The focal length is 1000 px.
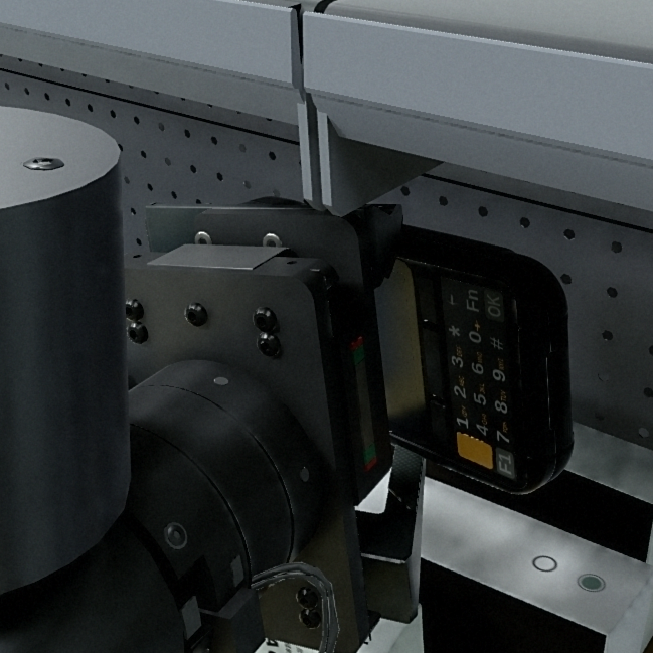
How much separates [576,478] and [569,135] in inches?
11.68

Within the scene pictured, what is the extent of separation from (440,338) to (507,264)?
3.6 centimetres

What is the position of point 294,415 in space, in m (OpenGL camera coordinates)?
(-0.007, -0.021, -0.232)

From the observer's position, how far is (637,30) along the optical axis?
13.5cm

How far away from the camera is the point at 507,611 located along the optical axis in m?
0.359

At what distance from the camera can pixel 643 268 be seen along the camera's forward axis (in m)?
0.475

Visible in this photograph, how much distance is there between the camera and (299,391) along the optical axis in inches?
9.00

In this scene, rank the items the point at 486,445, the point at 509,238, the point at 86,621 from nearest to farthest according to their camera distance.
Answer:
the point at 86,621
the point at 486,445
the point at 509,238

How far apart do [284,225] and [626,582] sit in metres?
0.205

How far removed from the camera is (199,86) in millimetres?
181

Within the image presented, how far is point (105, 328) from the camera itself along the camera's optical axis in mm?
145

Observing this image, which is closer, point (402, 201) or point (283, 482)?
point (283, 482)

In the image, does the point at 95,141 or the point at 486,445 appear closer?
the point at 95,141

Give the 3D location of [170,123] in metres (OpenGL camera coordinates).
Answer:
(-0.103, 0.134, -0.660)

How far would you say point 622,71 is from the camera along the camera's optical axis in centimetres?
12.4

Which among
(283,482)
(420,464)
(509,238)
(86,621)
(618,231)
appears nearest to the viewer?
(86,621)

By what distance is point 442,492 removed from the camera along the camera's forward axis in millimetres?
407

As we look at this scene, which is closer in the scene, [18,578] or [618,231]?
[18,578]

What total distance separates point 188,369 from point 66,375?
0.314 ft

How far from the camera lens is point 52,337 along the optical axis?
134 mm

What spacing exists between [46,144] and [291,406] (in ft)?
0.331

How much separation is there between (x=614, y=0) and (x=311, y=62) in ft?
0.155

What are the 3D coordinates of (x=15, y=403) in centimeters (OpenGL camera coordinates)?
(-4.1, -1.0, -13.4)
